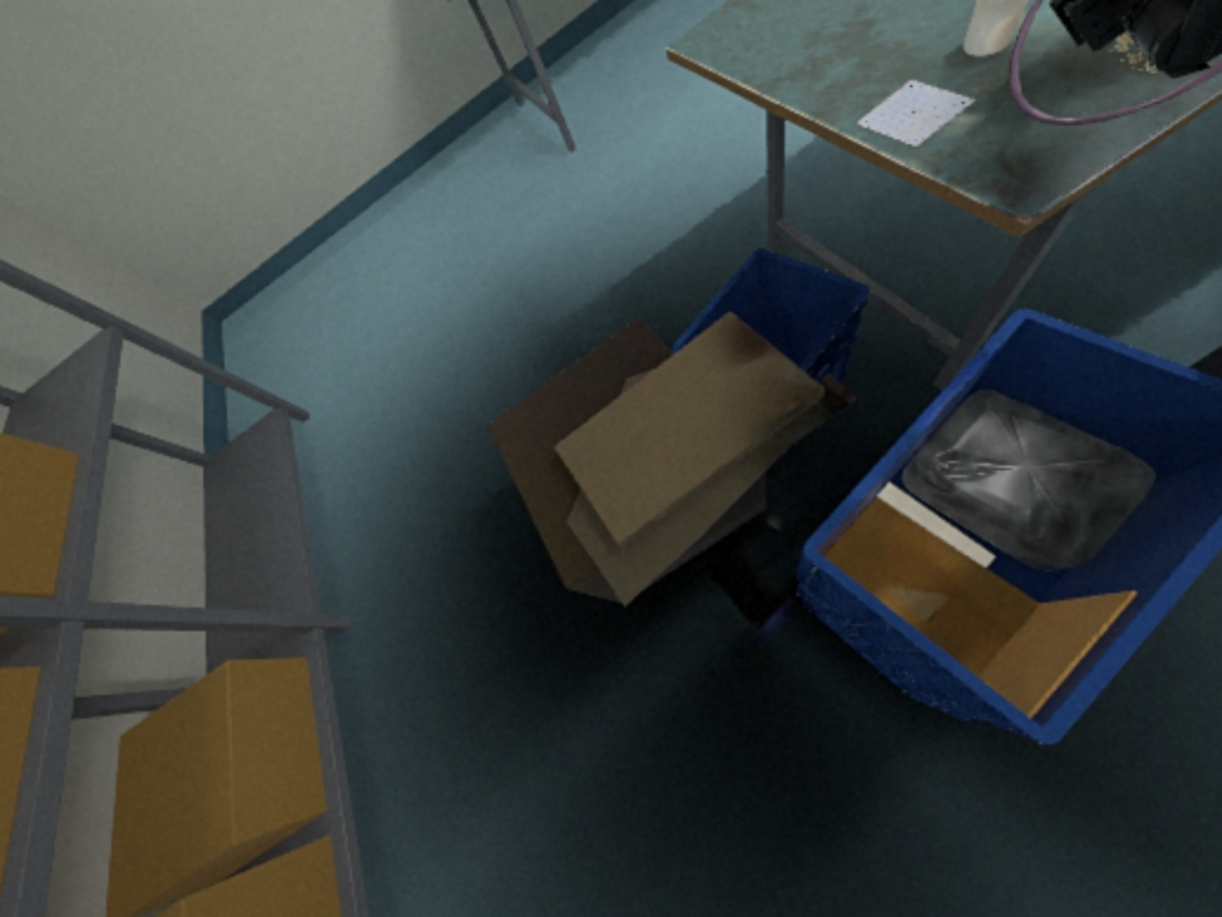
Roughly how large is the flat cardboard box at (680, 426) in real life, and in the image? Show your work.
Real size ~ 47.9 cm
Edges: (586, 497), (780, 352)
Size in the image = sqrt((780 - 586)**2 + (497 - 352)**2) = 242 px
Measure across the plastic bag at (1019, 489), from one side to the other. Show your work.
Real size ~ 22.2 cm
Edges: (988, 540), (1063, 421)
Size in the image = sqrt((1063 - 988)**2 + (540 - 421)**2) = 141 px
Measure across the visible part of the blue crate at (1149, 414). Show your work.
Real size ~ 53.1 cm
Edges: (907, 671), (1169, 360)
Size in the image = sqrt((1169 - 907)**2 + (671 - 360)**2) = 407 px
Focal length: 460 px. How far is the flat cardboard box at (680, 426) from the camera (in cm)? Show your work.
Distance from the camera = focal length * real size / size in the image = 460 * 47.9 / 242 = 91.0 cm
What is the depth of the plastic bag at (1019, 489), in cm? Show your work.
Distance from the camera = focal length * real size / size in the image = 460 * 22.2 / 141 = 72.4 cm
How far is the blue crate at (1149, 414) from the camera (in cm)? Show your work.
Distance from the camera = focal length * real size / size in the image = 460 * 53.1 / 407 = 60.0 cm
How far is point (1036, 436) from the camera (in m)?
0.736
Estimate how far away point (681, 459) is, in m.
0.879
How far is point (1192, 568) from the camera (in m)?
0.499
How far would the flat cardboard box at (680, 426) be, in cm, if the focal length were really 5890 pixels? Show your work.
Distance from the camera = focal length * real size / size in the image = 5890 * 47.9 / 242 = 1165.8 cm
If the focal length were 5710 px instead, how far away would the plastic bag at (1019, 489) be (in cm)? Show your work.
Distance from the camera = focal length * real size / size in the image = 5710 * 22.2 / 141 = 899.0 cm
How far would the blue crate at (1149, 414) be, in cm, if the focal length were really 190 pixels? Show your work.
Distance from the camera = focal length * real size / size in the image = 190 * 53.1 / 407 = 24.8 cm
